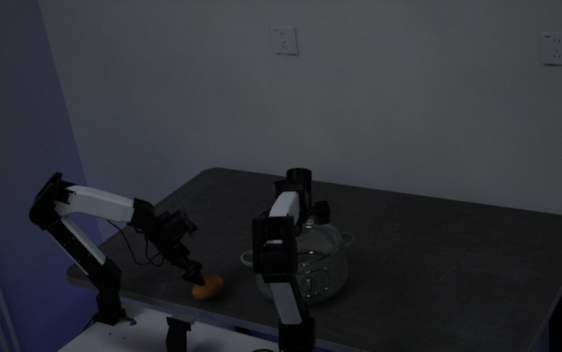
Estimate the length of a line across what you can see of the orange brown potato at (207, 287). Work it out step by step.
True span ≈ 8.9 cm
Edge pixels: (195, 298), (220, 277)
Span in pixels = √((220 − 195)² + (298 − 277)²) = 33 px
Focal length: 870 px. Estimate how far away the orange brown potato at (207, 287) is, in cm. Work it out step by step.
Distance = focal length × true span ÷ span in pixels = 870 × 8.9 ÷ 33 = 234.6 cm
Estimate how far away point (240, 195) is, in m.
2.927
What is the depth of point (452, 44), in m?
2.464
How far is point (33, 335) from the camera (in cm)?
345.4
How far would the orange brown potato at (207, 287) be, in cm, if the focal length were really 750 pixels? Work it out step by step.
Distance = focal length × true span ÷ span in pixels = 750 × 8.9 ÷ 33 = 202.3 cm
